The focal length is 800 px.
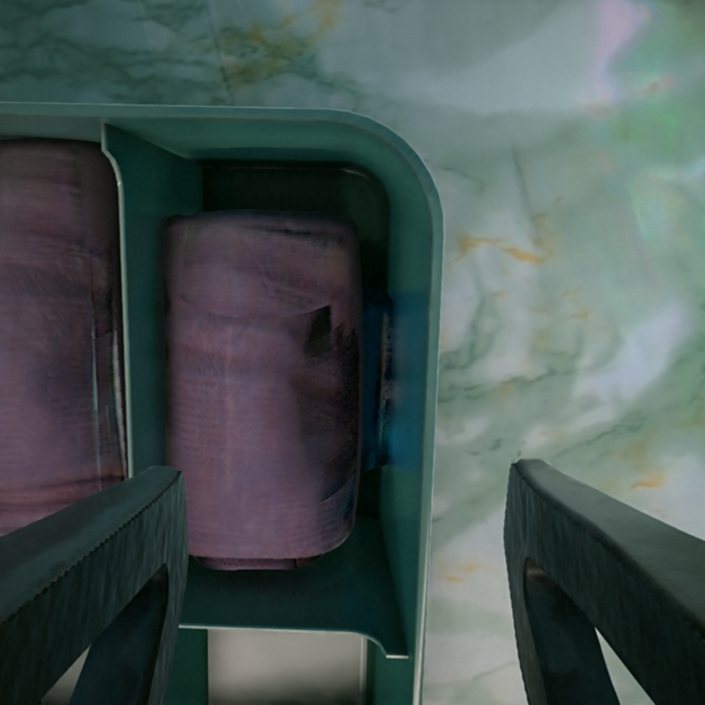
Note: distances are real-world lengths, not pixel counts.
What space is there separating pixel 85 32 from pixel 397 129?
94 mm

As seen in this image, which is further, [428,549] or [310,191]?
[310,191]

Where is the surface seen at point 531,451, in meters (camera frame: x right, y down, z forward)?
(0.055, 0.030, 0.246)

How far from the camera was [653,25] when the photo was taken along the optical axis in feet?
0.72

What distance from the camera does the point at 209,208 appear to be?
0.23m

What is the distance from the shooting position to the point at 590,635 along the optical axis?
0.09 m

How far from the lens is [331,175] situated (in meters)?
0.23

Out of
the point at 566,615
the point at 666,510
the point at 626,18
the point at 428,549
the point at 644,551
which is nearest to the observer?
the point at 644,551

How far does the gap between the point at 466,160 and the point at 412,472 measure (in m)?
0.10

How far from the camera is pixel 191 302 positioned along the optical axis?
0.18 meters

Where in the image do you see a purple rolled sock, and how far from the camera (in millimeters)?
(230, 439), 183 millimeters

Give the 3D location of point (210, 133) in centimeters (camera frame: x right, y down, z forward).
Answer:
(-3.0, -4.6, 17.0)

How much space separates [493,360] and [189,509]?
0.10 meters

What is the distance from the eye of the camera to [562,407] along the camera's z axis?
24.3cm

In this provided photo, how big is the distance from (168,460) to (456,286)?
9.8cm

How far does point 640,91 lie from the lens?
0.736 ft

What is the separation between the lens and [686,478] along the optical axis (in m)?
0.24

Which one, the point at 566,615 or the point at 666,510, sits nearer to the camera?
the point at 566,615
